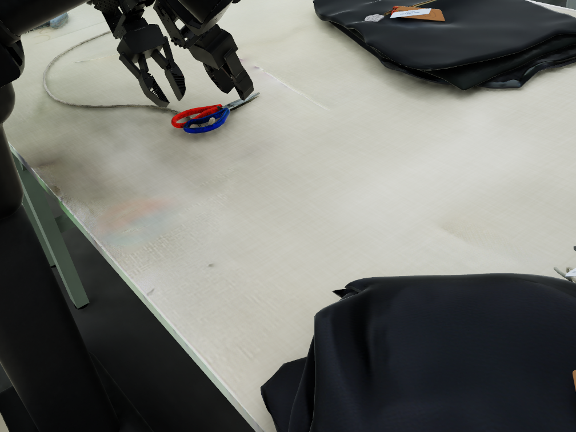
The scene depth at the cord located at (44,79) is 153 cm.
From the lens, the spot at pixel (32,39) is about 181 cm away.
Taking depth into account, the spot at pixel (486,339) and the cord located at (44,79) are 128 cm apart.
The z-distance from the camera to the spot at pixel (406,394) is 57 cm.
